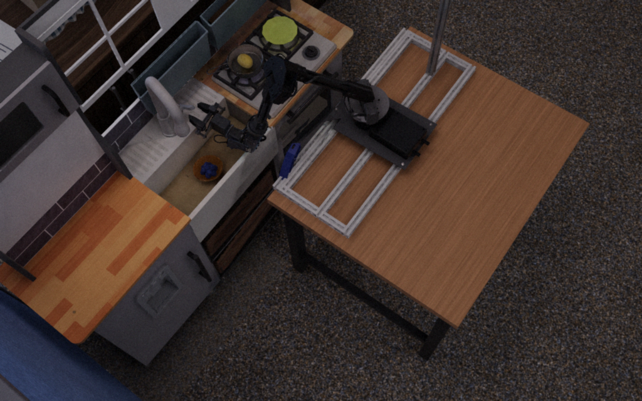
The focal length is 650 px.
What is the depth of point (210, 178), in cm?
175.4
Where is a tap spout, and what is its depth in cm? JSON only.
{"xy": [166, 101], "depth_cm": 146.4}
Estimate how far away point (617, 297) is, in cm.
203.8
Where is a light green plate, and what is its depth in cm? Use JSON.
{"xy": [286, 31], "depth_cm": 179.3}
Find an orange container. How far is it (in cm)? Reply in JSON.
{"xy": [198, 167], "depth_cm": 175.9}
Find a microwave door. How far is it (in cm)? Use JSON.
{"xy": [49, 93], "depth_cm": 122.1}
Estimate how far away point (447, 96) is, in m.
1.71
